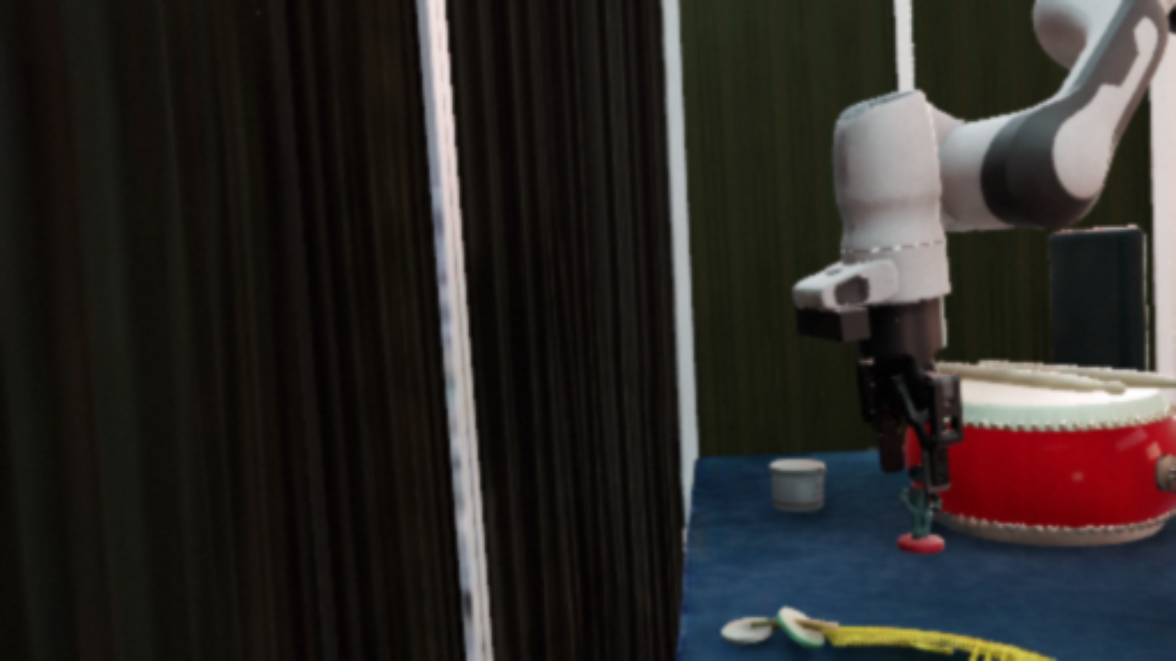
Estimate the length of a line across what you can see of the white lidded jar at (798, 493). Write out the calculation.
Actual span ~ 5.2 cm
Edges: (771, 493), (821, 493)
Span in pixels = 821 - 771 = 50 px
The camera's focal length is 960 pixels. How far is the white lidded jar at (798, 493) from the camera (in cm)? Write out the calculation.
Depth = focal length * actual span / span in pixels = 960 * 5.2 / 50 = 99.8 cm
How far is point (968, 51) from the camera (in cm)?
246.0
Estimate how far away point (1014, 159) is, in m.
0.76
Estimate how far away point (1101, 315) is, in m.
1.96
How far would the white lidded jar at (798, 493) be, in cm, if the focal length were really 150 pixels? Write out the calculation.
Depth = focal length * actual span / span in pixels = 150 * 5.2 / 50 = 15.6 cm
